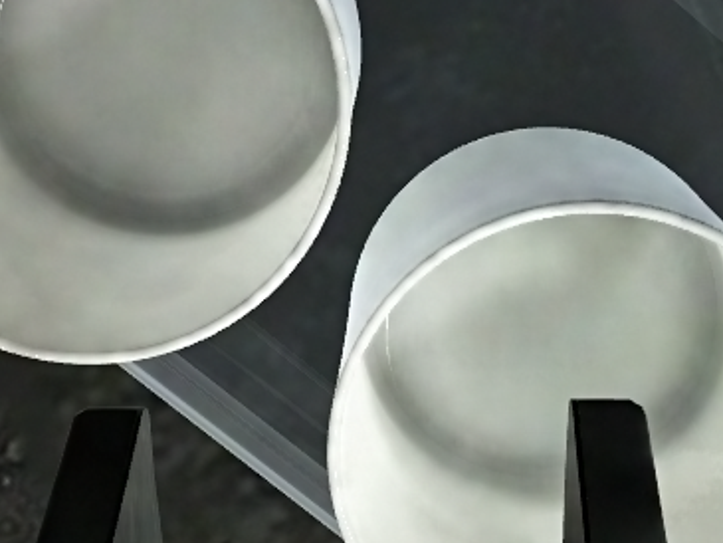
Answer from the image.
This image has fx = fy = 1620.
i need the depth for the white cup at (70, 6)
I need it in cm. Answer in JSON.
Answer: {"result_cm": 31.2}
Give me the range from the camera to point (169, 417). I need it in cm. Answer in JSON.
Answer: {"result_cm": 34.1}
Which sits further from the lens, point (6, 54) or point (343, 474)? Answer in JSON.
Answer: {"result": "point (6, 54)"}
